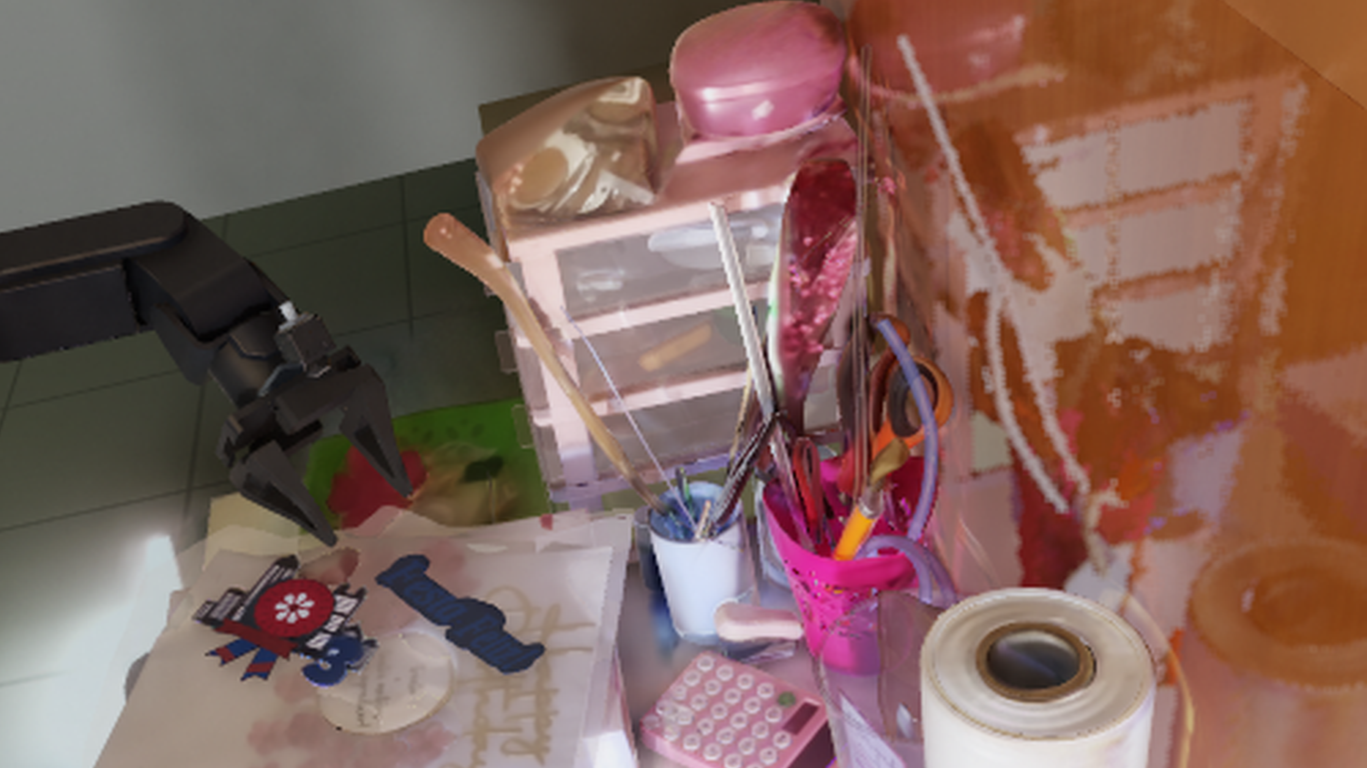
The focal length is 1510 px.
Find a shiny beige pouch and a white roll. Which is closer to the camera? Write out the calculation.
Shiny beige pouch: at (611, 146), depth ≈ 99.8 cm
White roll: at (1078, 714), depth ≈ 64.0 cm
Comparison: 64.0 < 99.8
Closer: white roll
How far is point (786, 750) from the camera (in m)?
0.977
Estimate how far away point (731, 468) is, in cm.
103.8
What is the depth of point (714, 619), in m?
1.051
